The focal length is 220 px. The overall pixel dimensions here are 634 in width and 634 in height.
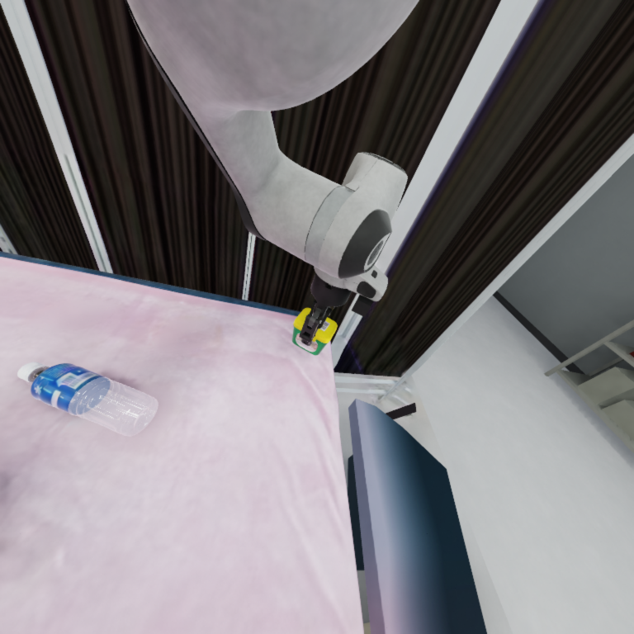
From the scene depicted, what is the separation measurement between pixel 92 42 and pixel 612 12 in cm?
108.7

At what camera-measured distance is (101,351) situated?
0.456 m

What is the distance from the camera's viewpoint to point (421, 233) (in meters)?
0.696

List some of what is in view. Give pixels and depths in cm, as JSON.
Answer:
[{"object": "clear plastic bottle", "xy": [63, 389], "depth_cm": 34.1}]

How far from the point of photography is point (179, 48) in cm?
7.5

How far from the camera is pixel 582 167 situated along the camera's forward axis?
606 millimetres

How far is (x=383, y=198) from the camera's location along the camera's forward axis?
0.843 feet

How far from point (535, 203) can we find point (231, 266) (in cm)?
107.9

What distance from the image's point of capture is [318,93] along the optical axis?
0.083m

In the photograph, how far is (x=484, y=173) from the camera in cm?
59.7

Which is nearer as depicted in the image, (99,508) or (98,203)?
(99,508)

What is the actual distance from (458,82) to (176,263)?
1.021 metres

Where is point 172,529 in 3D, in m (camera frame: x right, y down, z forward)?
(-0.199, 0.294, 0.310)

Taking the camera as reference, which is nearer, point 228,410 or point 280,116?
point 228,410

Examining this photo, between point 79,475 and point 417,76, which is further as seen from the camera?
point 417,76

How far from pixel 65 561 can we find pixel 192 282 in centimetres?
89.5

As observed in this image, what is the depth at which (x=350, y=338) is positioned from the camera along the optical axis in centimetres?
100.3

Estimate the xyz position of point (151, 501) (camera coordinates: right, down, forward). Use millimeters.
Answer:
(-239, 266, 324)
